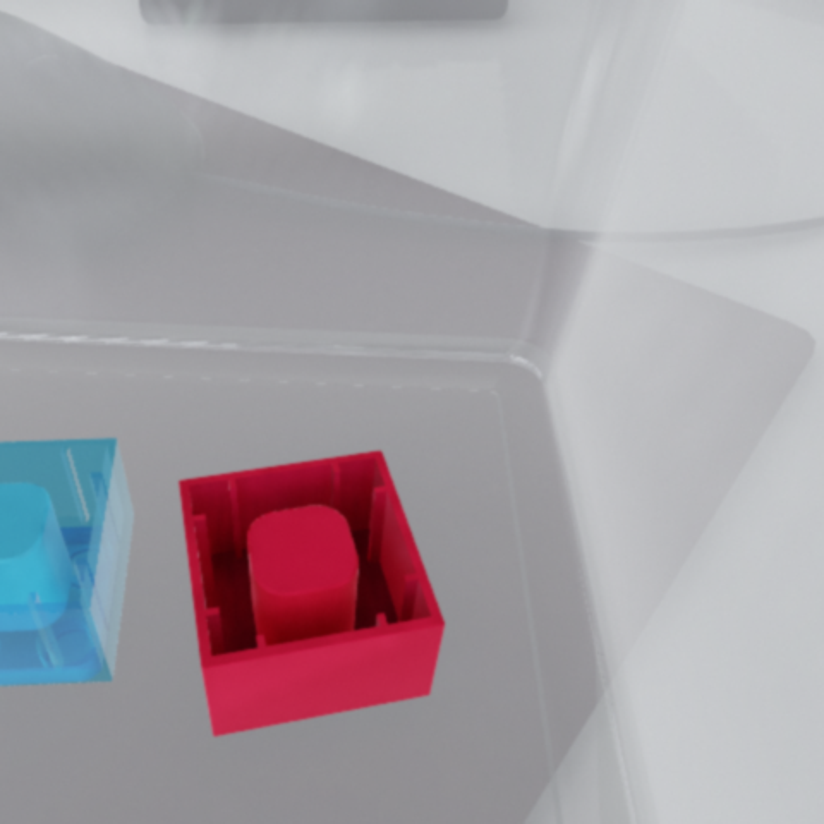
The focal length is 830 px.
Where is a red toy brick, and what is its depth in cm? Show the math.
Position in the image: (294, 548)
Opposite edges: (295, 463), (332, 713)
Apparent size = sqrt((332 - 295)^2 + (713 - 463)^2) = 253 px
Actual size ≈ 3.7 cm
Distance = focal length * actual size / apparent size = 830 * 3.7 / 253 = 12.1 cm
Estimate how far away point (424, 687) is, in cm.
11.9
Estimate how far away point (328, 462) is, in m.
0.13
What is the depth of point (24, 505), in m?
0.12
